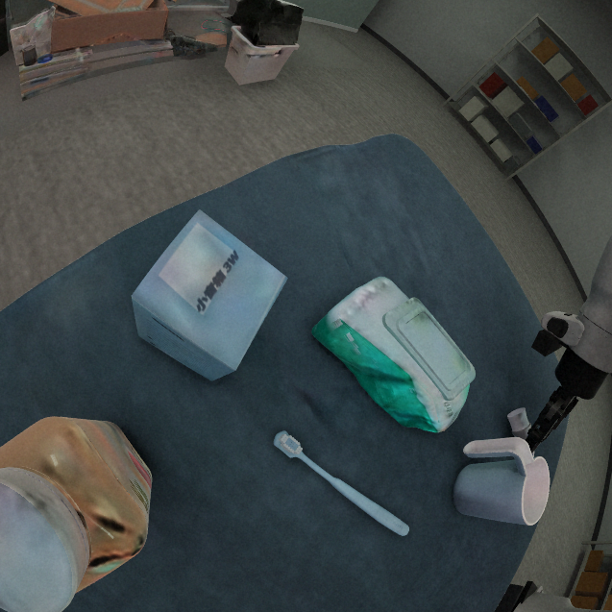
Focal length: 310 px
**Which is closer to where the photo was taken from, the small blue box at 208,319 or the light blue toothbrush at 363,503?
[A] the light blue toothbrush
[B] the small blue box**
[B] the small blue box

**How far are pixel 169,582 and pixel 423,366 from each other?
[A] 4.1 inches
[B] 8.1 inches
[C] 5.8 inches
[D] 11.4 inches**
[D] 11.4 inches

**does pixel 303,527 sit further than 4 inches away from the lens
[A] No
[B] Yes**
[B] Yes

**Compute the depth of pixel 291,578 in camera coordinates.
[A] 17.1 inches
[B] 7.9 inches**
[B] 7.9 inches

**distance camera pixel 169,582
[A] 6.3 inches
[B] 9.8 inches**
[A] 6.3 inches

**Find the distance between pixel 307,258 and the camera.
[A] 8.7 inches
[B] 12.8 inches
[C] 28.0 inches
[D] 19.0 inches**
[B] 12.8 inches

